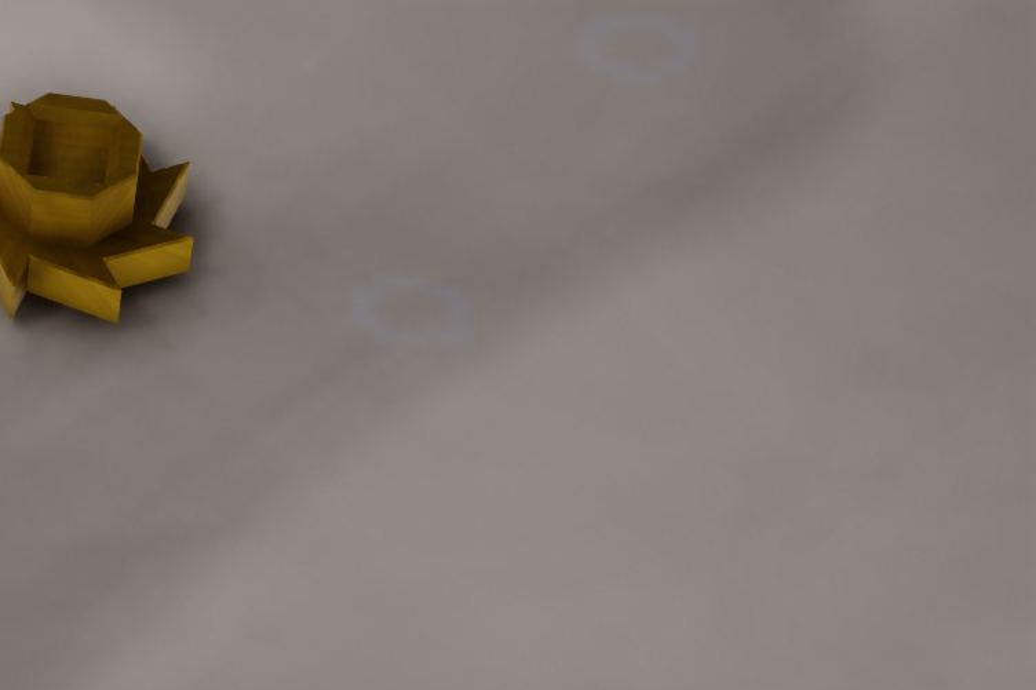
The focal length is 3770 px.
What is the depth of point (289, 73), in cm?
45.9
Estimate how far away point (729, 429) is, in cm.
43.1
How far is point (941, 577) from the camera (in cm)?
42.1
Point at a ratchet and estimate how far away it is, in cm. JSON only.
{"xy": [83, 212], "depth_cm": 42.3}
